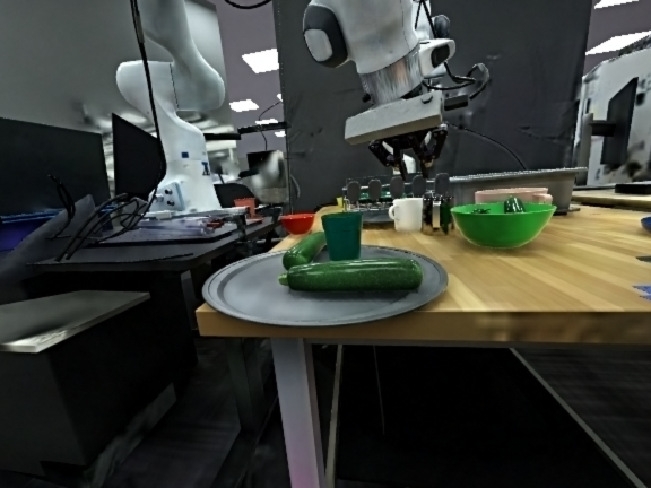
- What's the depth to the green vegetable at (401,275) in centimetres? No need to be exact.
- 30cm.
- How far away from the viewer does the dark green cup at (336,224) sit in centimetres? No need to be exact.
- 44cm.
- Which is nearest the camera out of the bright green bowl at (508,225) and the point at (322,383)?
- The bright green bowl at (508,225).
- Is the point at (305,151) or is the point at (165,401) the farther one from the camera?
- The point at (305,151).
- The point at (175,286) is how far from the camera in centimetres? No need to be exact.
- 113cm.
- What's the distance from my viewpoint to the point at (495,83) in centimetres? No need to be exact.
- 163cm.
